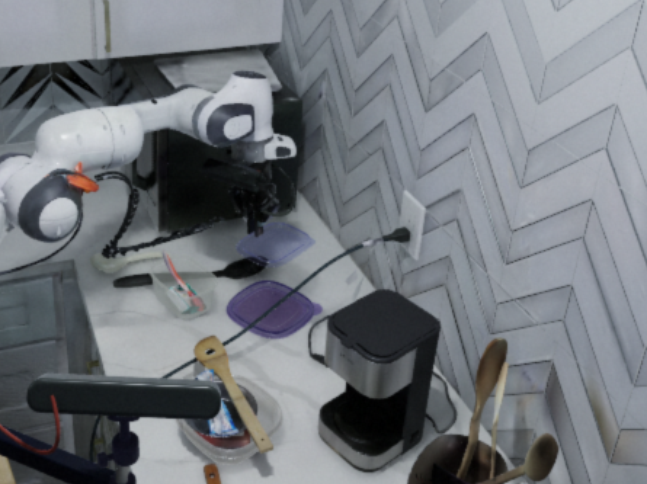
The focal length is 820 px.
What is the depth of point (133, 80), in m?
2.087
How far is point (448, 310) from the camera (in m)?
1.578
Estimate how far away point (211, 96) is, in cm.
158.9
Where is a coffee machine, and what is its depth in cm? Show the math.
Location: (378, 349)
Edges: (359, 470), (389, 290)
Size in pixels = √((389 - 359)² + (470 - 290)²) = 182 px
Physical size ≈ 30.7 cm
Depth = focal length × physical size / size in pixels = 820 × 30.7 / 182 = 138.3 cm
